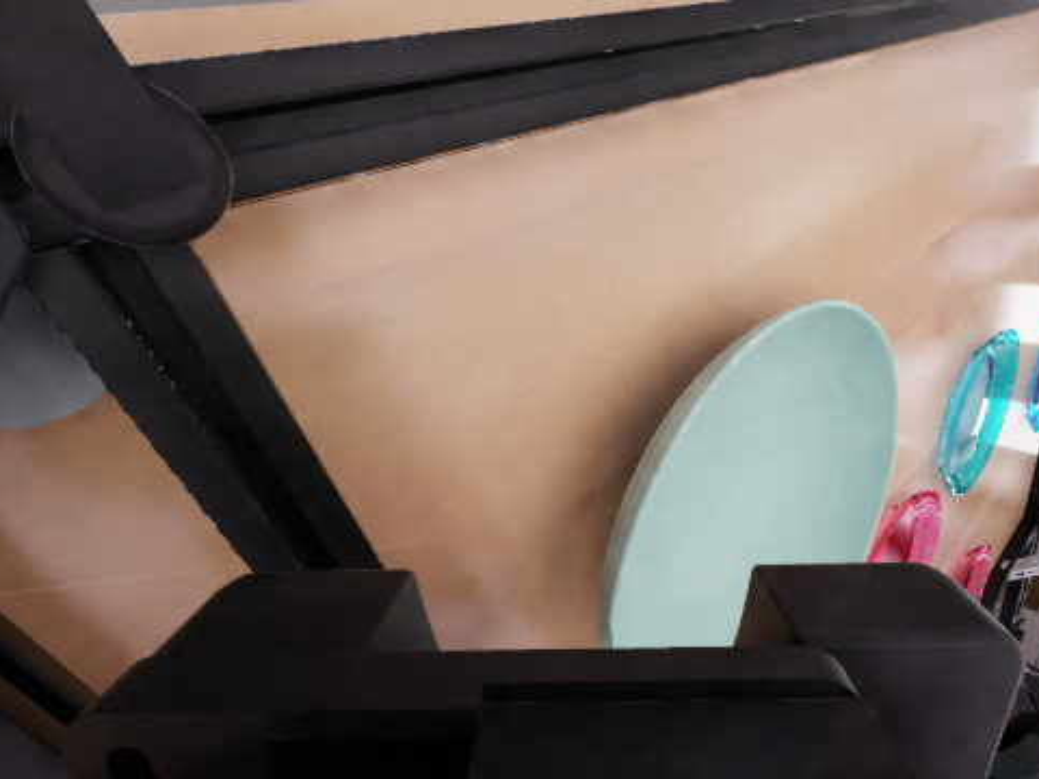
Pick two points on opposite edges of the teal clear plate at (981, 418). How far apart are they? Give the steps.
Real size: about 15.1 cm
Edges: (950, 490), (1003, 331)
Apparent size = sqrt((1003 - 950)^2 + (490 - 331)^2) = 168 px
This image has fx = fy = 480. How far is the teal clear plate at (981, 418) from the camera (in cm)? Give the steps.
Distance from the camera = focal length * real size / apparent size = 480 * 15.1 / 168 = 43.1 cm
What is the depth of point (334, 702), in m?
0.035
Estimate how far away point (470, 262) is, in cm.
12.5
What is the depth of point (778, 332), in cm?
18.7
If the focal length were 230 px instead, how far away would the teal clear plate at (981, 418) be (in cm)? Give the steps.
Distance from the camera = focal length * real size / apparent size = 230 * 15.1 / 168 = 20.7 cm
